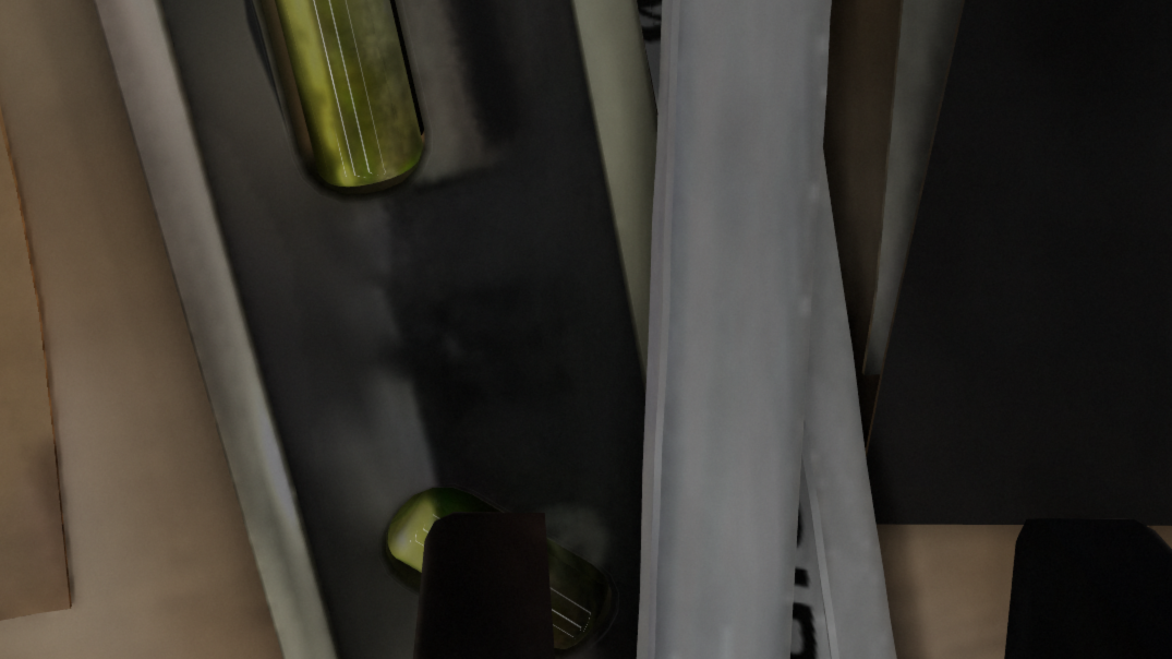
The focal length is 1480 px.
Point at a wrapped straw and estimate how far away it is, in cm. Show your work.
Location: (713, 423)
Edges: (652, 233), (815, 243)
Span in the image = sqrt((815 - 652)**2 + (243 - 233)**2) = 163 px
Actual span ~ 1.3 cm
Distance from the camera = focal length * actual span / span in the image = 1480 * 1.3 / 163 = 11.8 cm
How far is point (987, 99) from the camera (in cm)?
11.9
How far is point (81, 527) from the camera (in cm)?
14.9
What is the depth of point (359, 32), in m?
0.118
